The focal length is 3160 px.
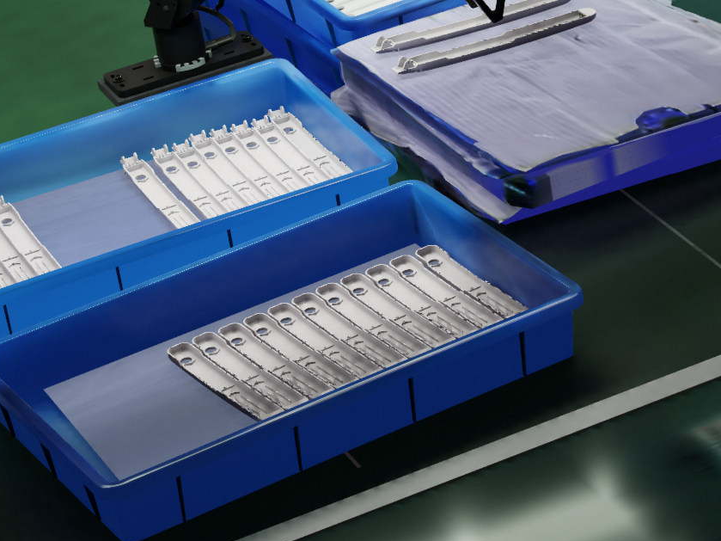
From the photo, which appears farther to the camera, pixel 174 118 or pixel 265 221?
pixel 174 118

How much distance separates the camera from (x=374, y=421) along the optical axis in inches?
126.18

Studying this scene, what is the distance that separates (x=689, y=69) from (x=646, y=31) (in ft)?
0.44

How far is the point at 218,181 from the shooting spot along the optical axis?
3.77 meters

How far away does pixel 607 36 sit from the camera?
379.7 centimetres

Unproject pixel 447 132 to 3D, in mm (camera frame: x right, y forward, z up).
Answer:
(99, 3614, 157)

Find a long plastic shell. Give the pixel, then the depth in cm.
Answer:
(519, 38), 380.0 cm

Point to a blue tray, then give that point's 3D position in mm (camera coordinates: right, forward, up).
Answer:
[352, 240], at (-9, 3530, 34)

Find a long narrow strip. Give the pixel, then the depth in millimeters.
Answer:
(286, 395), 3299 millimeters

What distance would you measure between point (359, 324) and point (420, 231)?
18.9cm

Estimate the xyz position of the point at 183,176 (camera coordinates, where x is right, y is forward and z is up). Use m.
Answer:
(-0.213, 3.799, 0.112)

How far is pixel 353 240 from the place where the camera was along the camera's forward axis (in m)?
3.53

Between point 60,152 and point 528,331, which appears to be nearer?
point 528,331

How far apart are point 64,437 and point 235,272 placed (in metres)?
0.29

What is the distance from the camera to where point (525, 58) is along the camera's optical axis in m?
3.77

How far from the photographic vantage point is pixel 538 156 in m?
3.51

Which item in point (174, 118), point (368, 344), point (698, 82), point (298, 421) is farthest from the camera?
point (174, 118)

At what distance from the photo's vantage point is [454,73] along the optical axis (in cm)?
375.8

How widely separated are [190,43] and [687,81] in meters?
0.68

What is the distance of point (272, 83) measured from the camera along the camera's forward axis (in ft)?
12.81
